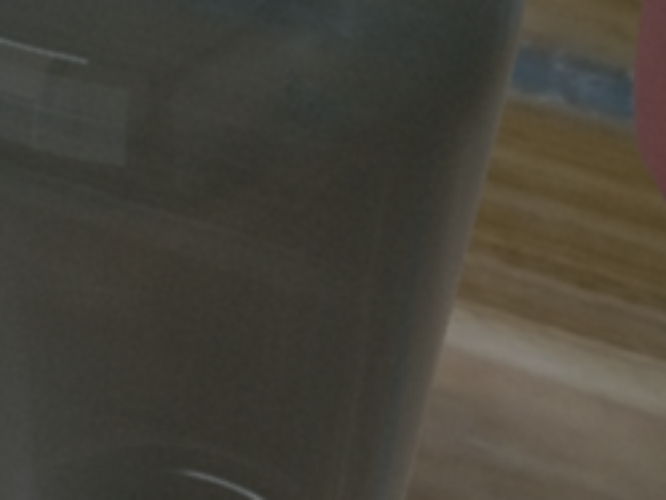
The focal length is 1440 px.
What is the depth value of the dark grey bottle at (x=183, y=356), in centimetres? 12.5 centimeters
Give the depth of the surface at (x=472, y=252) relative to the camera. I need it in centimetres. 29.2 centimeters
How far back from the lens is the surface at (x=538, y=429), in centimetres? 26.3 centimeters
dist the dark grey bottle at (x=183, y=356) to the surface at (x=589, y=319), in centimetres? 16.9 centimeters
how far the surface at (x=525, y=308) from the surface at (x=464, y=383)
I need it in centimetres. 2.3 centimeters
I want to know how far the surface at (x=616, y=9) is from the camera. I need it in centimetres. 35.1 centimeters
